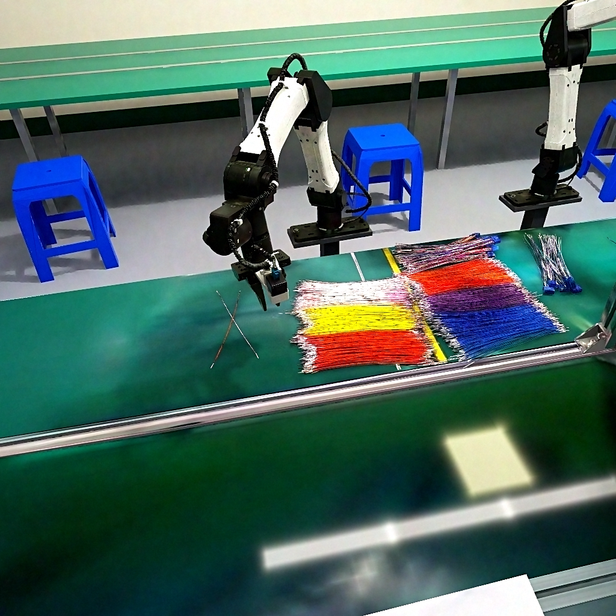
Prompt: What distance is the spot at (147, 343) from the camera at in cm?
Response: 102.5 centimetres

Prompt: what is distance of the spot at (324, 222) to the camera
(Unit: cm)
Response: 126.9 centimetres

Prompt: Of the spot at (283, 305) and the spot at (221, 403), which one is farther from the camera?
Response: the spot at (283, 305)

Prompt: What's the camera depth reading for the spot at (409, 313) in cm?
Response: 105.7 centimetres

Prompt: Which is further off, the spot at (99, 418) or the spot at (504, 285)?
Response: the spot at (504, 285)

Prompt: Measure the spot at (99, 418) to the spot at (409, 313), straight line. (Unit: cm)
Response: 63.0 centimetres

